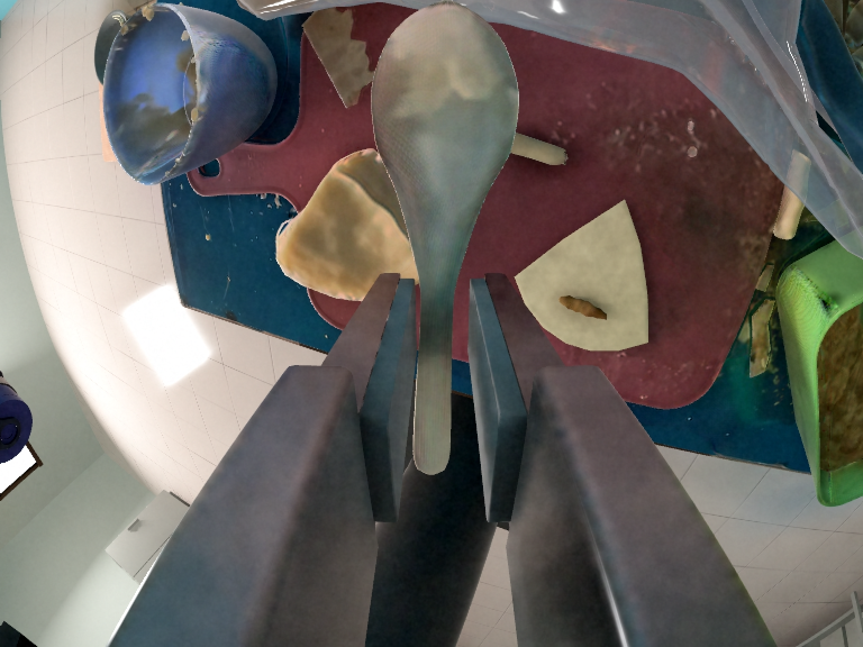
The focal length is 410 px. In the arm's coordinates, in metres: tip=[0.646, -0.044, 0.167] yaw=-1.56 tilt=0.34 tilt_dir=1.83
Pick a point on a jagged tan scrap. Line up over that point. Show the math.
Jagged tan scrap: at (329, 25)
Going straight down, the gripper lands at: (520, 209)
Error right in the picture ≈ -0.097 m
Error up in the picture ≈ 0.095 m
Picture right, in the arm's axes = (cos(yaw), sin(yaw)) = (cos(-1.56), sin(-1.56)) = (0.011, -1.000)
Picture up, in the arm's axes = (-sin(yaw), cos(yaw)) = (1.000, 0.011)
Move = error right · picture right + error up · picture up = -0.097 · (0.011, -1.000) + 0.095 · (1.000, 0.011) = (0.094, 0.098) m
New position = tip + move = (0.646, -0.044) + (0.094, 0.098) = (0.740, 0.054) m
Length of the move = √(0.094² + 0.098²) = 0.136 m
Lined up already (within 0.02 m)? 0.136 ≥ 0.02, so no
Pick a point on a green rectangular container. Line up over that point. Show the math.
Green rectangular container: at (818, 303)
Going straight down, the gripper lands at: (520, 209)
Error right in the picture ≈ 0.132 m
Error up in the picture ≈ -0.006 m
Picture right, in the arm's axes = (cos(yaw), sin(yaw)) = (cos(-1.56), sin(-1.56)) = (0.011, -1.000)
Picture up, in the arm's axes = (-sin(yaw), cos(yaw)) = (1.000, 0.011)
Move = error right · picture right + error up · picture up = 0.132 · (0.011, -1.000) + (-0.006) · (1.000, 0.011) = (-0.005, -0.132) m
New position = tip + move = (0.646, -0.044) + (-0.005, -0.132) = (0.641, -0.176) m
Length of the move = √((-0.005)² + (-0.132)²) = 0.132 m
Lined up already (within 0.02 m)? 0.132 ≥ 0.02, so no
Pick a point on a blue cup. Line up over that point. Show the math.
Blue cup: at (154, 34)
Going straight down, the gripper lands at: (520, 209)
Error right in the picture ≈ -0.191 m
Error up in the picture ≈ 0.111 m
Picture right, in the arm's axes = (cos(yaw), sin(yaw)) = (cos(-1.56), sin(-1.56)) = (0.011, -1.000)
Picture up, in the arm's axes = (-sin(yaw), cos(yaw)) = (1.000, 0.011)
Move = error right · picture right + error up · picture up = -0.191 · (0.011, -1.000) + 0.111 · (1.000, 0.011) = (0.109, 0.192) m
New position = tip + move = (0.646, -0.044) + (0.109, 0.192) = (0.755, 0.148) m
Length of the move = √(0.109² + 0.192²) = 0.221 m
Lined up already (within 0.02 m)? 0.221 ≥ 0.02, so no
